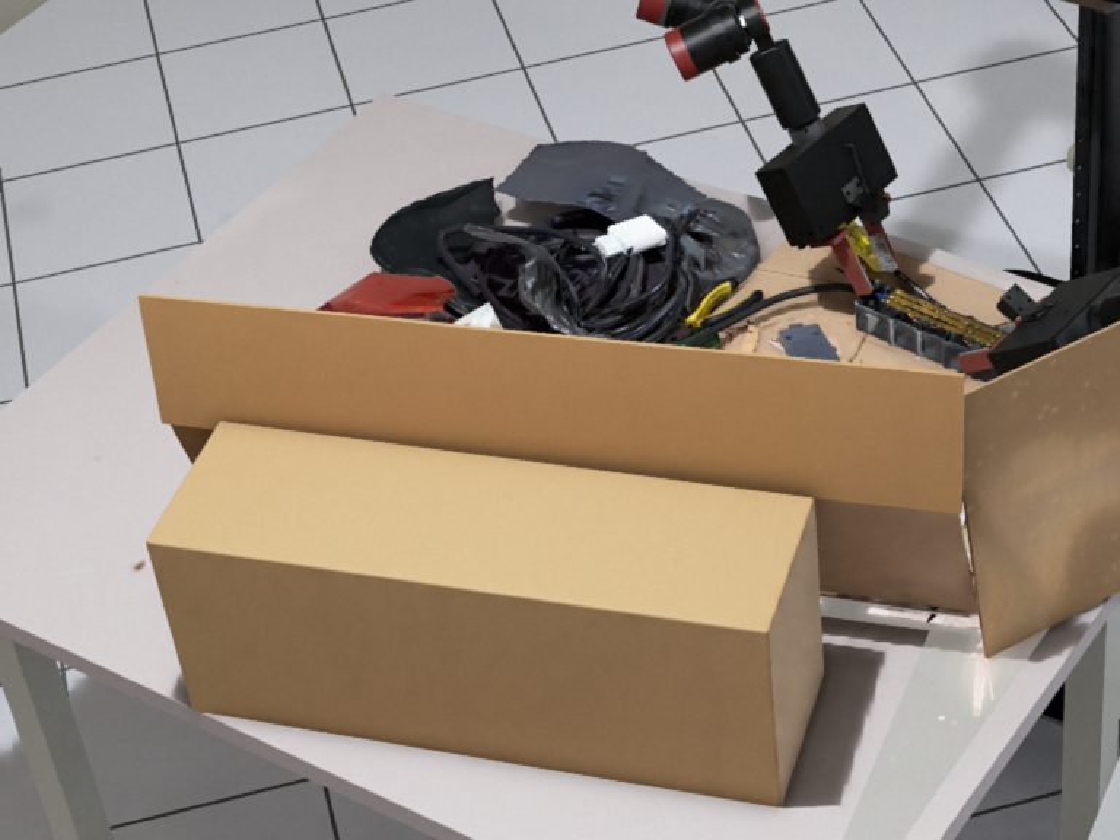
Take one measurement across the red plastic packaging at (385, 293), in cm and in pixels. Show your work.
True size ≈ 11.8 cm
Endpoints: (342, 291), (451, 298)
Size in the image = √((451 − 342)² + (298 − 291)²) = 109 px
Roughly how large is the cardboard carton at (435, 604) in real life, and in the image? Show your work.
True size ≈ 59.1 cm
Endpoints: (153, 567), (823, 656)
Size in the image = √((823 − 153)² + (656 − 567)²) = 676 px
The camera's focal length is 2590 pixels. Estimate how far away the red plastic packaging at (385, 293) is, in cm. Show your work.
Depth = focal length × true size / size in the image = 2590 × 11.8 / 109 = 280.4 cm
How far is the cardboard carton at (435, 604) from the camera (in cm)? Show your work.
Depth = focal length × true size / size in the image = 2590 × 59.1 / 676 = 226.4 cm
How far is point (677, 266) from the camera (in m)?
2.797
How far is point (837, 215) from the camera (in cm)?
262.6
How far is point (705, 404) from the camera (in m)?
2.210
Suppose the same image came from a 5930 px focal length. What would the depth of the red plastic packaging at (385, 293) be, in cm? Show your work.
Depth = focal length × true size / size in the image = 5930 × 11.8 / 109 = 642.0 cm
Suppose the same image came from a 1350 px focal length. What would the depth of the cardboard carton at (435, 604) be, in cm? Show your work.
Depth = focal length × true size / size in the image = 1350 × 59.1 / 676 = 118.0 cm
